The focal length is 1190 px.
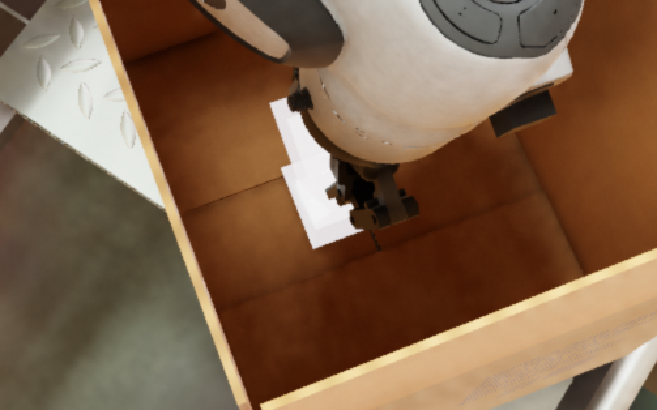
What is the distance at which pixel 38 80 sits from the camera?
2.979 feet

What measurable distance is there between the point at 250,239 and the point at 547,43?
46.6 cm

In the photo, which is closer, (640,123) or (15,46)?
(640,123)

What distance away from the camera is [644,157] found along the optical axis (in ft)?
2.255

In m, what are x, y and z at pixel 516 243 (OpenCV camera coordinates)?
(0.136, 0.028, 0.874)

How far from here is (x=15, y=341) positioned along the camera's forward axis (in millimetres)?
1322

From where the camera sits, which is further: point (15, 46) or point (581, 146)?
point (15, 46)

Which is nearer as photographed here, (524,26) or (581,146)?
(524,26)

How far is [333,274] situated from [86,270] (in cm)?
55.7

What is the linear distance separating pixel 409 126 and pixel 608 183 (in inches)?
11.04

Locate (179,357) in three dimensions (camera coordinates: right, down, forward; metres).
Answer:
(-0.165, 0.169, 1.326)

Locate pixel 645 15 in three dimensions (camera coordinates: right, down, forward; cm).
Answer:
(16.3, -9.8, 61.7)

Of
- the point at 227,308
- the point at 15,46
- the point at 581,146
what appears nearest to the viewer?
the point at 581,146

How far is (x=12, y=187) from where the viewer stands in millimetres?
1367

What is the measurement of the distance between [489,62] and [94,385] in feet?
3.202

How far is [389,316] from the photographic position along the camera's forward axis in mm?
856

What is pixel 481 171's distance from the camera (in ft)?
2.926

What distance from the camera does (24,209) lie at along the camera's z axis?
136.1 cm

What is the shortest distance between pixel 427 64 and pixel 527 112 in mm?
180

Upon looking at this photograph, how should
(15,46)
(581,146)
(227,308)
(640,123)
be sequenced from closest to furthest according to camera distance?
1. (640,123)
2. (581,146)
3. (227,308)
4. (15,46)

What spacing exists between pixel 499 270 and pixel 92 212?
63.6 cm

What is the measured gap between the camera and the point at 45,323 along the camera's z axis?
1329 millimetres

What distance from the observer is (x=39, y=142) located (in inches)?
54.44
